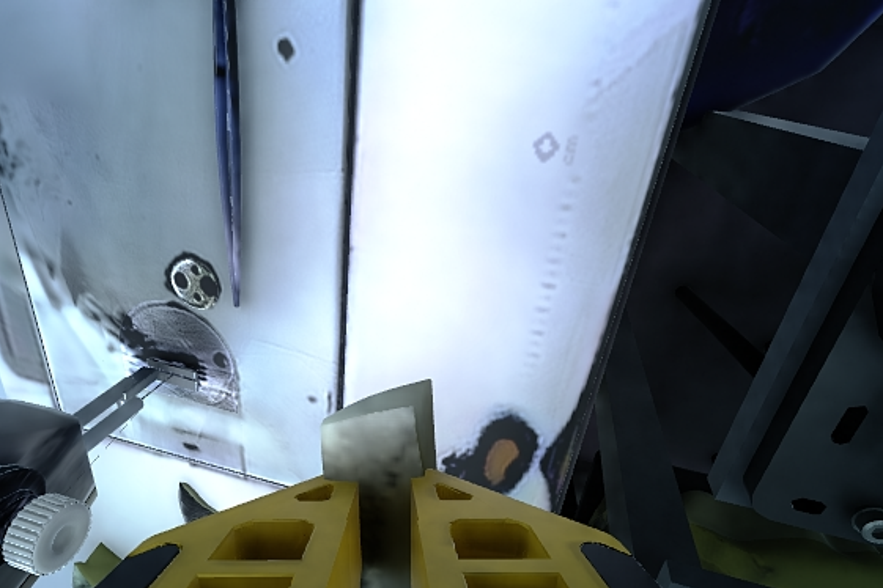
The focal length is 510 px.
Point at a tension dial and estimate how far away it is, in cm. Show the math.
Location: (43, 522)
Opposite edges: (14, 519), (79, 547)
Span in the image = sqrt((79 - 14)^2 + (547 - 519)^2) = 71 px
Real span: about 1.8 cm
Depth = focal length * real span / span in the image = 510 * 1.8 / 71 = 12.9 cm
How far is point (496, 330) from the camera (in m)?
0.209
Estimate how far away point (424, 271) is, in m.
0.207
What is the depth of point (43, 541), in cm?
12.3
